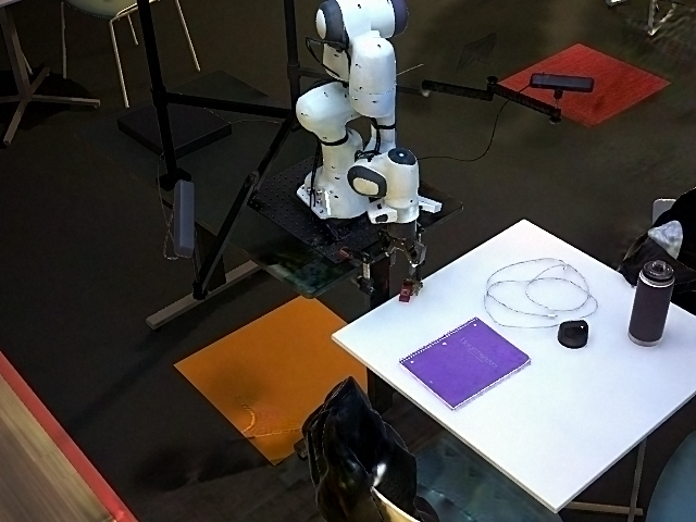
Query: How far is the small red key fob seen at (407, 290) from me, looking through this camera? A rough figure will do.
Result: The camera is 2.7 m from the small red key fob seen at (407, 290).
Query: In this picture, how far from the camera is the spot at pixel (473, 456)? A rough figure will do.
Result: I'd say 2.6 m.
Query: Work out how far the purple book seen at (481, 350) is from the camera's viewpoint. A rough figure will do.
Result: Around 2.5 m.
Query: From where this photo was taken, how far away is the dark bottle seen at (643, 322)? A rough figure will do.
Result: Close to 2.5 m.
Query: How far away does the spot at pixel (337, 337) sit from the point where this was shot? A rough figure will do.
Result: Depth: 2.6 m.
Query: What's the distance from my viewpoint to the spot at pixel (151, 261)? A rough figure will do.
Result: Its depth is about 4.0 m.
